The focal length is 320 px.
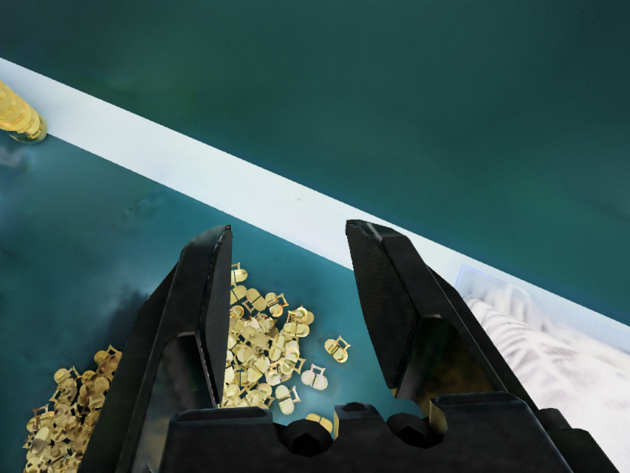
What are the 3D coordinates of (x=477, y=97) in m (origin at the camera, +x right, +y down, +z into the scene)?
(0.166, -0.143, 0.343)

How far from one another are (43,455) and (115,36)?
38.9 cm

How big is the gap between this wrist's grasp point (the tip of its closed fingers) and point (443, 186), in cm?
24.2

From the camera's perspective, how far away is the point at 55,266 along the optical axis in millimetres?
256

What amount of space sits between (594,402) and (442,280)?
216 mm

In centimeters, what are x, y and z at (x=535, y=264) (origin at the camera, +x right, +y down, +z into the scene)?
(19.2, 2.4, 29.5)

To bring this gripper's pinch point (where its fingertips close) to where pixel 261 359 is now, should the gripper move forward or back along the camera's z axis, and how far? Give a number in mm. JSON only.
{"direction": "forward", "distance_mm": 125}

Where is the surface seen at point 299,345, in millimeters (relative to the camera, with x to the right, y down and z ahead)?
(-13, 87, 255)

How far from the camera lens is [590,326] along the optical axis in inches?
10.86

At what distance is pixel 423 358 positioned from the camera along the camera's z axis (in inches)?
2.66

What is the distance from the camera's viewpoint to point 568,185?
12.62 inches

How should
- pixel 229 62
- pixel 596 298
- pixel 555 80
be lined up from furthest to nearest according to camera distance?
pixel 555 80 > pixel 229 62 > pixel 596 298

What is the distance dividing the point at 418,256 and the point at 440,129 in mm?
294

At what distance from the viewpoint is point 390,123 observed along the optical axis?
32.6 centimetres

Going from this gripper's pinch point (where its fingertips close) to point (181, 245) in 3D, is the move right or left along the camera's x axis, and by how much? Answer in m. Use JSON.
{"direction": "left", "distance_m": 0.108}

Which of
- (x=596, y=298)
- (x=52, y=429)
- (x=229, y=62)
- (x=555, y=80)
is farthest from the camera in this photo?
(x=555, y=80)

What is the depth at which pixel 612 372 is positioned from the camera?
0.769 feet

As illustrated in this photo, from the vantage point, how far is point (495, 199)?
0.311 meters

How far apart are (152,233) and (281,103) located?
178 mm

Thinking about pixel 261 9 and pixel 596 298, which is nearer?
pixel 596 298

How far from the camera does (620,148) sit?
1.106 feet

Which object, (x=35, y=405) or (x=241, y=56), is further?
(x=241, y=56)

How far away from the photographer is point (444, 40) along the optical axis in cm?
36.2

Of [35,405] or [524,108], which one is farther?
[524,108]

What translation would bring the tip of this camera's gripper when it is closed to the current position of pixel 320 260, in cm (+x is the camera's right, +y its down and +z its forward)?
(1.2, 2.3, 16.6)

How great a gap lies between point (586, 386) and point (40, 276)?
409mm

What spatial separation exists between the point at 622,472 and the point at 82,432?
12.97 inches
